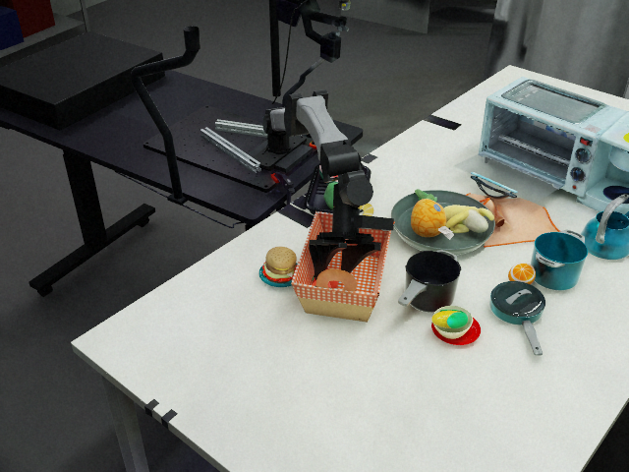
Q1. What is the depth value of the yellow stuffed banana at <454, 216>? Use m. Digits only.
A1. 1.71

Q2. Which object, the orange stuffed pineapple at <423, 223> or pixel <325, 428>, has more distance to the camera?
A2. orange stuffed pineapple at <423, 223>

Q3. Depth check: is the light blue toaster oven at <520, 155> in front of the black pot at <428, 268> from the camera's point of view? True or false?
A3. False

Q4. From the camera, how far is the teal pot at <568, 249>? Use m. Digits only.
A4. 1.62

